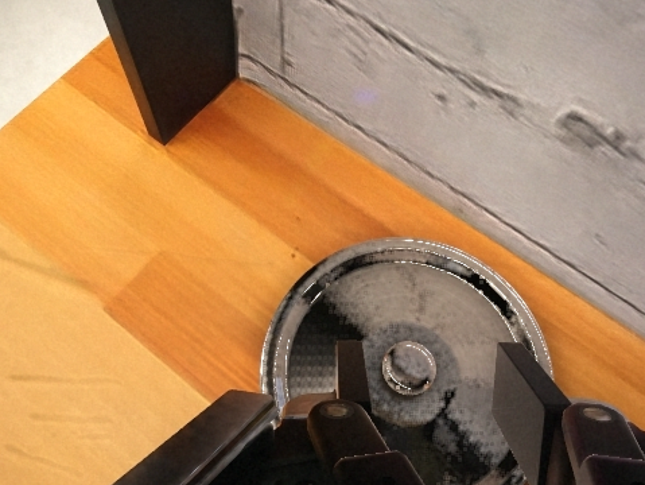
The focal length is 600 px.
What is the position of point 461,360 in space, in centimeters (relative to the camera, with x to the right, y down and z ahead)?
(4.7, 4.0, 20.3)

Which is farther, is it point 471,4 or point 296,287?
point 296,287

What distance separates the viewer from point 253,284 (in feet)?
0.71

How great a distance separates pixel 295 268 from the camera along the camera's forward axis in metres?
0.22

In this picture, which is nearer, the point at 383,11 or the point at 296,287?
the point at 383,11

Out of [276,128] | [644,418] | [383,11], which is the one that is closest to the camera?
[383,11]

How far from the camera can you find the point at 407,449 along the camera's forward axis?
0.19 meters

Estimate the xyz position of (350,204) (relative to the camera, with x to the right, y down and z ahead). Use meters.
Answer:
(0.011, -0.015, 0.230)

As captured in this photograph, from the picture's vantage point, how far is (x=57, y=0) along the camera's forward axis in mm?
1022

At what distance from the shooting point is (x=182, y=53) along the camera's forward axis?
214 mm

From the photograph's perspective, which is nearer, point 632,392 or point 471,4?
point 471,4

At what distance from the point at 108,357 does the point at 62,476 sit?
3.9 cm

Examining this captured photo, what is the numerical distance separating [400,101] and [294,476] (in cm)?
13.0

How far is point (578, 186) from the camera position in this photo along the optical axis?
17.6 centimetres

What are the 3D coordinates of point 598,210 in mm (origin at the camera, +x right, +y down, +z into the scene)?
(82, -9, 178)

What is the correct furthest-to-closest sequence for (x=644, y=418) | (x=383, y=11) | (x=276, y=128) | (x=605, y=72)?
(x=276, y=128) → (x=644, y=418) → (x=383, y=11) → (x=605, y=72)

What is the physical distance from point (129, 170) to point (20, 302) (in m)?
0.06

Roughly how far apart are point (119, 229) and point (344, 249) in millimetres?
86

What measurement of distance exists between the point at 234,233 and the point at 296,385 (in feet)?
0.20

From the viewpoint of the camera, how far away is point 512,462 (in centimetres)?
19.1

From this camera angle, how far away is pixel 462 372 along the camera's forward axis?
0.660 ft

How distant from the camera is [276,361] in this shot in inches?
7.99

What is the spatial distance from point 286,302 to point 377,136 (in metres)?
0.07
